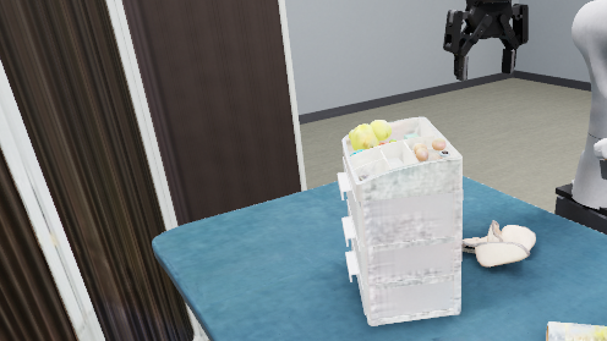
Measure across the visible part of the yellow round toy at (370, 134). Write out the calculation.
Physical size ~ 6.4 cm
Edge pixels: (351, 141), (391, 128)
Size in pixels = sqrt((391 - 351)**2 + (141 - 128)**2) = 42 px
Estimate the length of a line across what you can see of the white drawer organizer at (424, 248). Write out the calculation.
Physical size ~ 31.8 cm
Edge pixels: (395, 121), (415, 320)
Size in pixels = sqrt((415 - 395)**2 + (320 - 121)**2) = 200 px
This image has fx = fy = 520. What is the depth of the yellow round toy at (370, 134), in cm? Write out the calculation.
Distance = focal length * physical size / size in pixels = 520 * 6.4 / 42 = 79.2 cm
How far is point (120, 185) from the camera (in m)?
1.380
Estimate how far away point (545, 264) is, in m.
0.898
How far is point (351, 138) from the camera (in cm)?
80.6
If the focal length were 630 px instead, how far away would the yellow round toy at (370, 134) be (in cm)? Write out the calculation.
Distance = focal length * physical size / size in pixels = 630 * 6.4 / 42 = 96.0 cm
